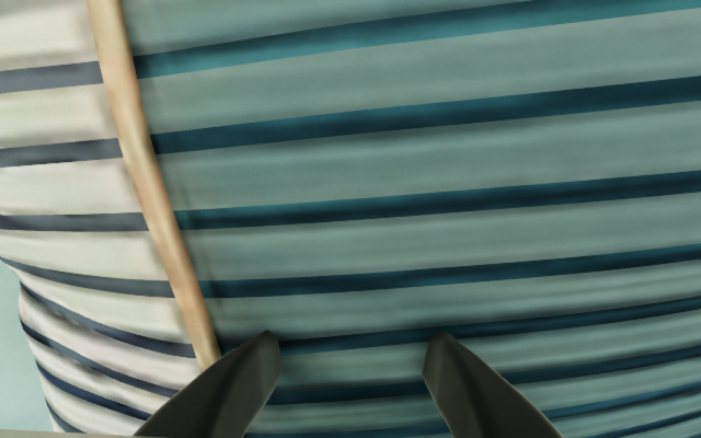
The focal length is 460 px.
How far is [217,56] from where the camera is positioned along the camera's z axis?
138mm

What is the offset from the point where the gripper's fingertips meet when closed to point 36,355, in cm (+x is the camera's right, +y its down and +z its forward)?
(-17.1, 2.5, 5.8)

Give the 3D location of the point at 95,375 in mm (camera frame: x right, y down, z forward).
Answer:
(-120, 73, 215)

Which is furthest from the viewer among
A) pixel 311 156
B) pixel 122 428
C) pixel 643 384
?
pixel 122 428

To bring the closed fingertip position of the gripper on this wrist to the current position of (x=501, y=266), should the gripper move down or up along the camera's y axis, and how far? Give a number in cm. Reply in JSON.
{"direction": "up", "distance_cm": 3.2}

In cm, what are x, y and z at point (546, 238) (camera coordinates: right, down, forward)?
(6.3, 0.6, 14.8)

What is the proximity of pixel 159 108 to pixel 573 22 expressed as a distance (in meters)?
0.124

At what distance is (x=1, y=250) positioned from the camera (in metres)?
0.213

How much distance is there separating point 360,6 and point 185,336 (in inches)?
5.45

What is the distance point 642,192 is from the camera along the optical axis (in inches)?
5.52

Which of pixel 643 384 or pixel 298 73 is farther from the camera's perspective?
pixel 643 384

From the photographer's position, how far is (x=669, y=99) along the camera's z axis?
0.419 ft

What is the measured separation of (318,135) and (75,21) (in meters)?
0.086

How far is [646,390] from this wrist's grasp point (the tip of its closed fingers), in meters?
0.126

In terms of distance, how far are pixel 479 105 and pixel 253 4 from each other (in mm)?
71

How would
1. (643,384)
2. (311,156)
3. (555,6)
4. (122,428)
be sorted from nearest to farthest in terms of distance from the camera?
(555,6)
(311,156)
(643,384)
(122,428)

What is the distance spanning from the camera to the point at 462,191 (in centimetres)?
14.3

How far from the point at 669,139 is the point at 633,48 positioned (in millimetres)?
30

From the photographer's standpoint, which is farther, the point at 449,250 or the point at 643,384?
the point at 643,384

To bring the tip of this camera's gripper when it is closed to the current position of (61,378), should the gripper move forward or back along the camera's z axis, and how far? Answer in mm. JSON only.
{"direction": "forward", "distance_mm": 44}

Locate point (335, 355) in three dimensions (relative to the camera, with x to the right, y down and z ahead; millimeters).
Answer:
(-6, 53, 177)

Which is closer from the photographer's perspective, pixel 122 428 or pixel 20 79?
pixel 20 79

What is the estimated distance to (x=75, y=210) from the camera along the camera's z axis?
172 mm

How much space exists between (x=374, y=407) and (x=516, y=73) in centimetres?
13.9

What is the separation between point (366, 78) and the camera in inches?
5.23

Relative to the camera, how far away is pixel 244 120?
0.142 m

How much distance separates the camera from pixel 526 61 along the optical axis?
126 mm
